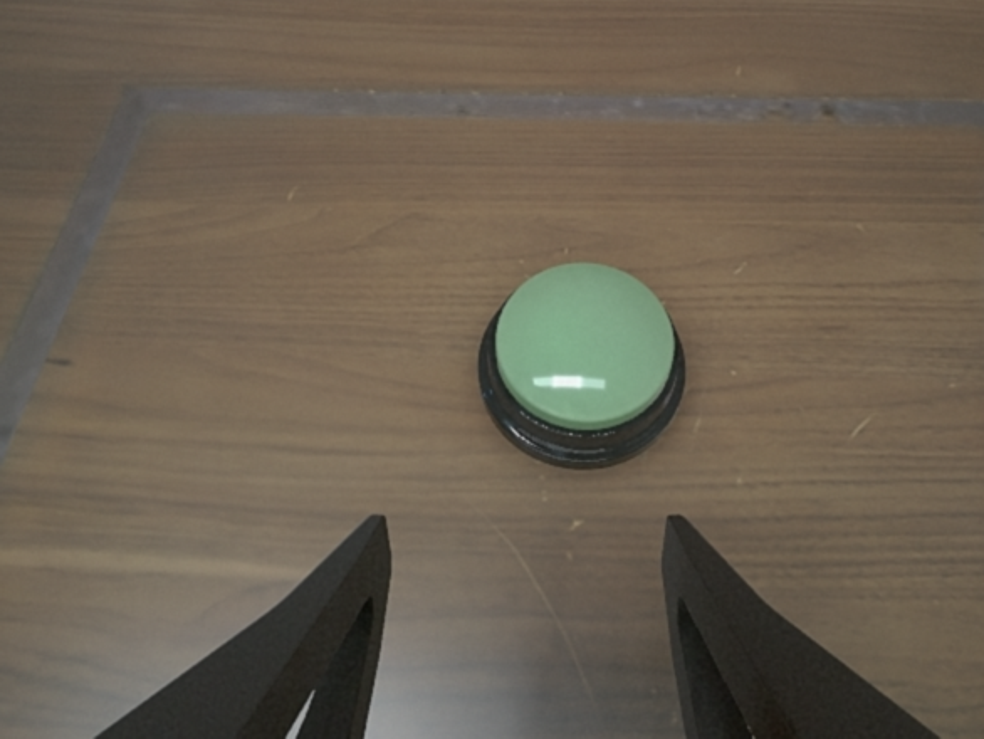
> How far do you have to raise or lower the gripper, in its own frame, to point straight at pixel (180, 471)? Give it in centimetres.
down: 8.2 centimetres
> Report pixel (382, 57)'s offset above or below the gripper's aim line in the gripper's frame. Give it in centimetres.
up: 5.2 centimetres
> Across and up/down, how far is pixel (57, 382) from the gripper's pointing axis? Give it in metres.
left: 0.207 metres, down: 0.060 metres
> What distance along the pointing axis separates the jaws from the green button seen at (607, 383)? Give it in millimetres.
about 112 millimetres
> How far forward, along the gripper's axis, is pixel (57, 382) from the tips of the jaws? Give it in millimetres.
about 148 millimetres
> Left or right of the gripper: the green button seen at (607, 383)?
right
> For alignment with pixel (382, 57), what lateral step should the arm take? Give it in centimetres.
left: 8.7 centimetres
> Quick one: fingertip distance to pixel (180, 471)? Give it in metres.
about 0.202 metres
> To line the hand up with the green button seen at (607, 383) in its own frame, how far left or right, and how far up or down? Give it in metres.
right: 0.028 metres, down: 0.037 metres
